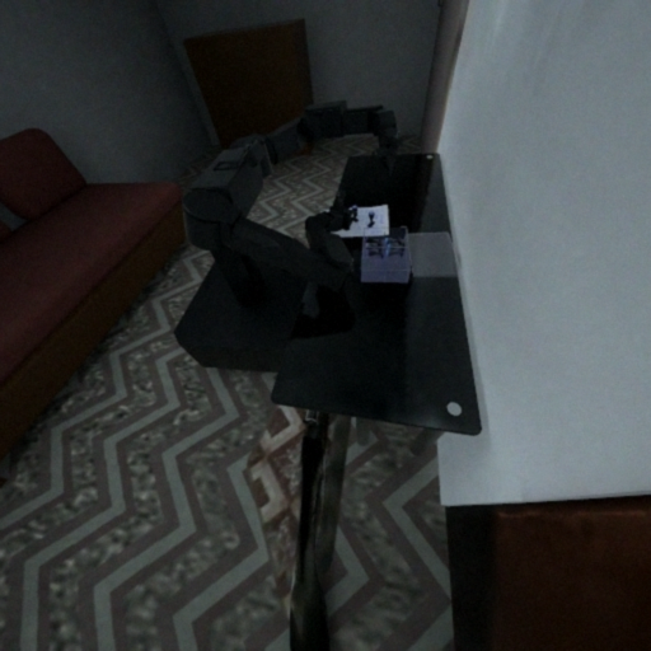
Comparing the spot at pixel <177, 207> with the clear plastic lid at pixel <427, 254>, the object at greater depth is the spot at pixel <177, 207>.
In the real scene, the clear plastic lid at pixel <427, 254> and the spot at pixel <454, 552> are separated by 92.5 centimetres, point to point.
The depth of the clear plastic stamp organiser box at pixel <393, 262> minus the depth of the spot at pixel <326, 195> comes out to -130.1 centimetres.
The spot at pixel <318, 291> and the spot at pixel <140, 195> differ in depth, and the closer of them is the spot at pixel <318, 291>.
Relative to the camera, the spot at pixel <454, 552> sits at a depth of 74.1 centimetres.
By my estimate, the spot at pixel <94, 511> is 95.7 centimetres from the camera.
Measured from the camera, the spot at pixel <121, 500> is 97.0 centimetres away.
